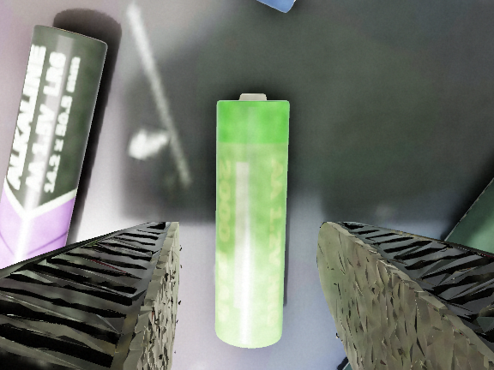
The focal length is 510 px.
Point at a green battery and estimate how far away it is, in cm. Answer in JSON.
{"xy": [261, 184], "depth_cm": 9.5}
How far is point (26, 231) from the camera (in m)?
0.097
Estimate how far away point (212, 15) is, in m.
0.104
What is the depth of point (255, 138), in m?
0.094
